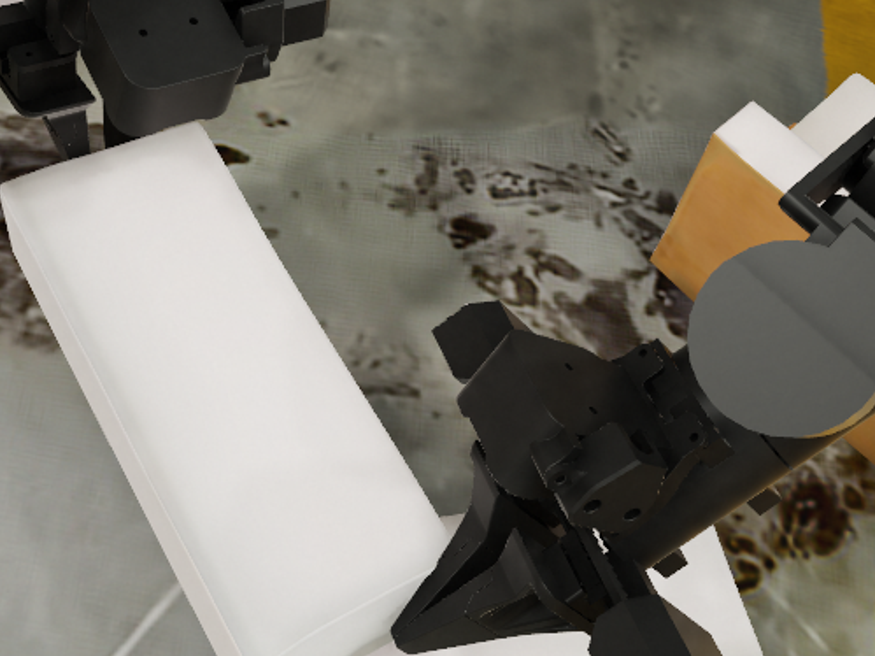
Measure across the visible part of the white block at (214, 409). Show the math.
Physical size ~ 9.5 cm
Endpoints: (117, 459), (334, 348)
Apparent size = sqrt((334 - 117)**2 + (459 - 348)**2) = 244 px
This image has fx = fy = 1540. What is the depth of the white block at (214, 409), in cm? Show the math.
Distance = focal length * physical size / apparent size = 1540 * 9.5 / 244 = 60.0 cm
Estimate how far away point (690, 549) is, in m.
0.67
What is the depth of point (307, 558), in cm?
56.1
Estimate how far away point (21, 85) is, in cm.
59.1
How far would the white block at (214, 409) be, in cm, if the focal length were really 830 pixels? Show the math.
Distance = focal length * physical size / apparent size = 830 * 9.5 / 244 = 32.3 cm
